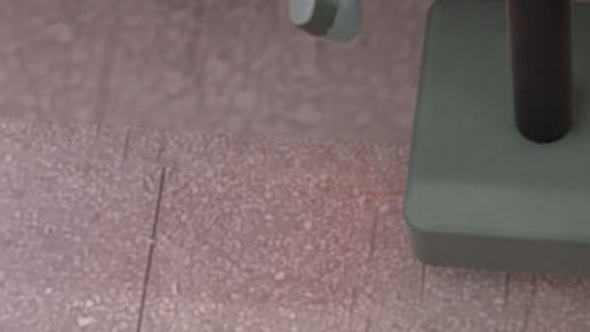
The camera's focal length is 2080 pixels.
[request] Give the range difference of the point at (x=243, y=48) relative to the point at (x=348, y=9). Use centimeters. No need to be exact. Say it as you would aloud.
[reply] One hundred thirty-three centimetres.
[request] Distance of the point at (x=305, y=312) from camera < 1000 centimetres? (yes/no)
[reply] Yes.
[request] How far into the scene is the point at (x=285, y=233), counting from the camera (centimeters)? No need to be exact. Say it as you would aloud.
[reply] Four hundred seventy-five centimetres.
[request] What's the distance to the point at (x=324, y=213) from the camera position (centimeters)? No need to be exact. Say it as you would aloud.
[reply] Four hundred seventy-six centimetres.
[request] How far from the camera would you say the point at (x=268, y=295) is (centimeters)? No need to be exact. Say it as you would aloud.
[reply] Four hundred seventy centimetres.
